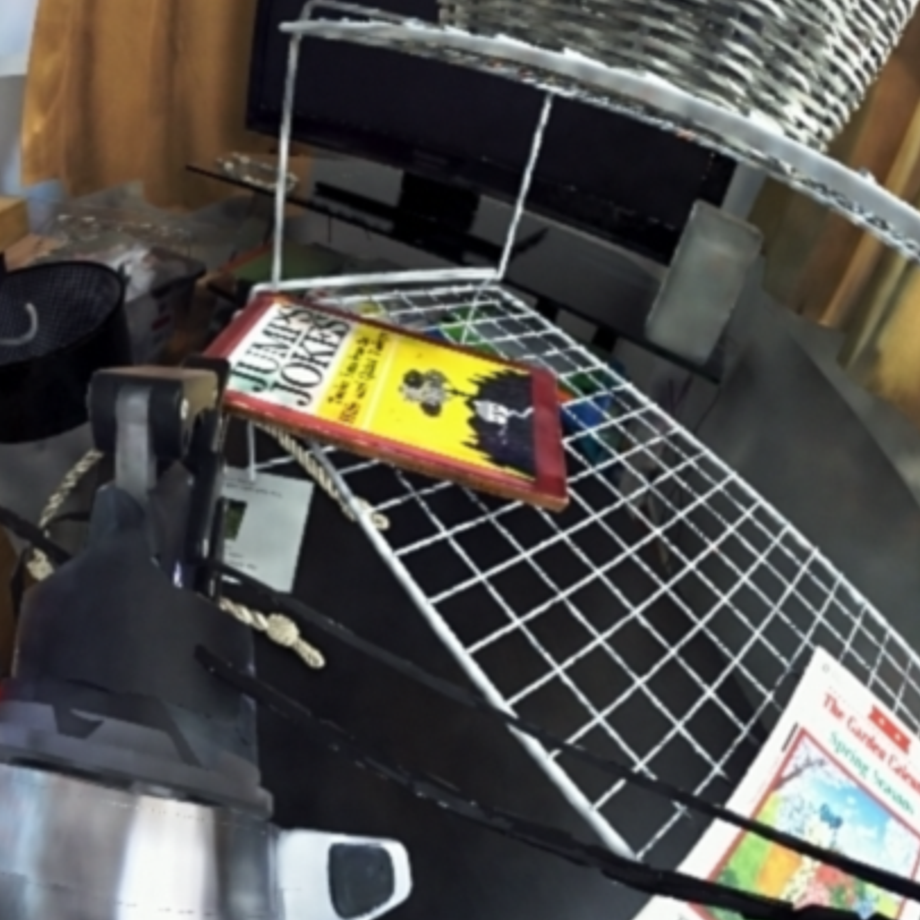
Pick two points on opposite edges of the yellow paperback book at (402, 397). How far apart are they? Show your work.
Physical span ≈ 17.7 cm
Endpoints: (213, 343), (561, 444)
Apparent span = sqrt((561 - 213)^2 + (444 - 343)^2) = 362 px
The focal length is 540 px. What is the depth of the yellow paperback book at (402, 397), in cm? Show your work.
Depth = focal length * physical span / apparent span = 540 * 17.7 / 362 = 26.4 cm
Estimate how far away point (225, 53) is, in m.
1.090
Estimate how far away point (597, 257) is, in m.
1.008
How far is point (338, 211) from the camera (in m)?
0.877
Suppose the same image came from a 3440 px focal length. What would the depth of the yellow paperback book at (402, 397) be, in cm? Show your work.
Depth = focal length * physical span / apparent span = 3440 * 17.7 / 362 = 168.2 cm
